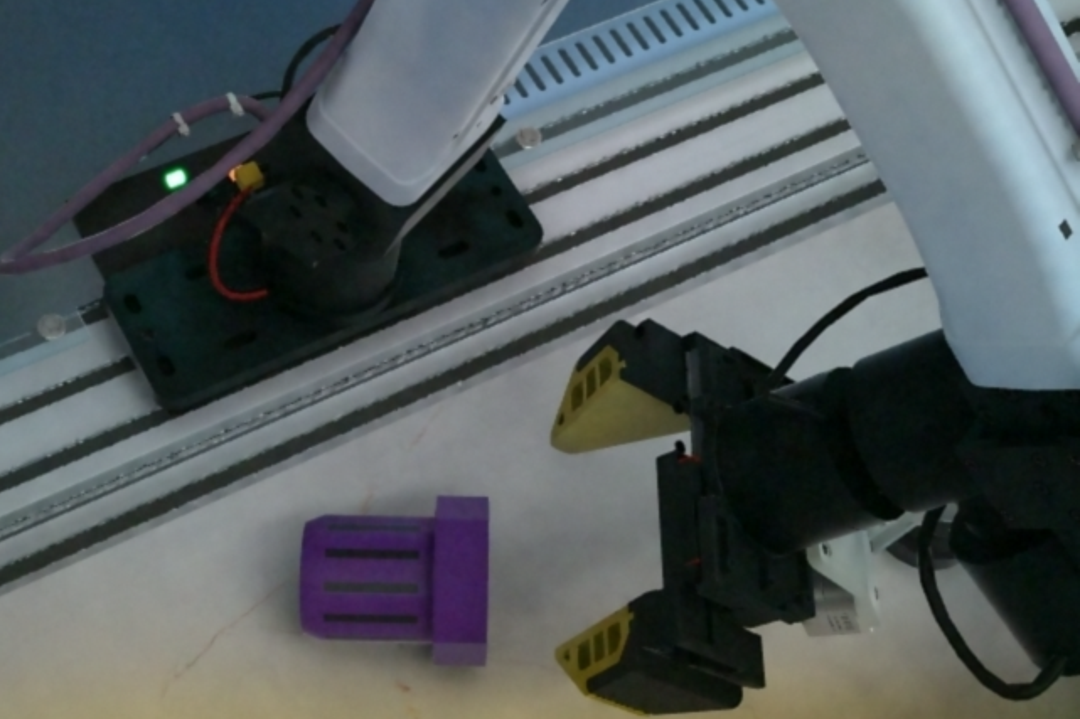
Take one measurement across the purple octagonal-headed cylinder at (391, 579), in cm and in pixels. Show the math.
True size ≈ 7.6 cm
Endpoints: (300, 578), (488, 581)
Size in pixels = sqrt((488 - 300)^2 + (581 - 578)^2) = 188 px
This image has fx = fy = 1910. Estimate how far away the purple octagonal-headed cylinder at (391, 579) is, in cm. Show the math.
Depth = focal length * true size / size in pixels = 1910 * 7.6 / 188 = 77.2 cm
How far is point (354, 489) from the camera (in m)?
0.842
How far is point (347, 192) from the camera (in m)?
0.753
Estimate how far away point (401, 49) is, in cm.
67.4
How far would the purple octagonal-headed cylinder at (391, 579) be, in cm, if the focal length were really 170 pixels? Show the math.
Depth = focal length * true size / size in pixels = 170 * 7.6 / 188 = 6.9 cm
